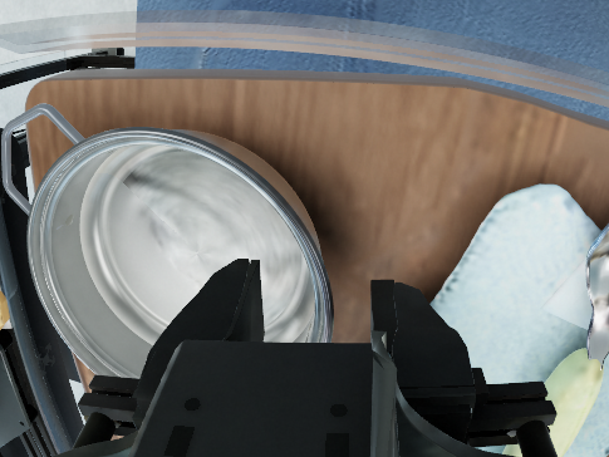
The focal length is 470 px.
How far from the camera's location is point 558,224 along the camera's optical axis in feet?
0.393

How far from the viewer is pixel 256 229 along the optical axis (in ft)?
0.491

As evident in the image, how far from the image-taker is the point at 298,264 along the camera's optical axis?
15.2 cm

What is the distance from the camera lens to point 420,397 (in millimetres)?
76

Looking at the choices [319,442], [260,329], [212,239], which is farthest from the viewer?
[212,239]

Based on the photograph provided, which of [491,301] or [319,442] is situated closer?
[319,442]

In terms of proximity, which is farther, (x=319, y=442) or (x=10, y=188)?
(x=10, y=188)

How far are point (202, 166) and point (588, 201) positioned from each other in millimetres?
121

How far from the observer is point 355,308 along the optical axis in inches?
6.18

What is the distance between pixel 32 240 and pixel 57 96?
5.1 centimetres

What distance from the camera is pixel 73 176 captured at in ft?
0.411

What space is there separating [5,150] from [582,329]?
19.6 centimetres

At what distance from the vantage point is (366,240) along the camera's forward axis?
5.73 inches

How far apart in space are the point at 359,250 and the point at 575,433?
0.329 feet

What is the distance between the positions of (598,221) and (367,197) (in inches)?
2.94

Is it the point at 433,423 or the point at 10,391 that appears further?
the point at 10,391

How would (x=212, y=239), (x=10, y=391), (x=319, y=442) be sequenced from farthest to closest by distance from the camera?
(x=10, y=391), (x=212, y=239), (x=319, y=442)

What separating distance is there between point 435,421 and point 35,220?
12.5cm

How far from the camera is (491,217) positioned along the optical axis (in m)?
0.123

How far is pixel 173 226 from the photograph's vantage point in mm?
155

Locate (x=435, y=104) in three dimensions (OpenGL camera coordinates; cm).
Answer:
(3.6, 3.5, -12.4)

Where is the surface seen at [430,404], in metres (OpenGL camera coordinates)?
(0.022, -0.031, -0.076)

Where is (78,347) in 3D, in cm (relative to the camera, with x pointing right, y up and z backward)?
(-8.2, -4.1, -15.0)
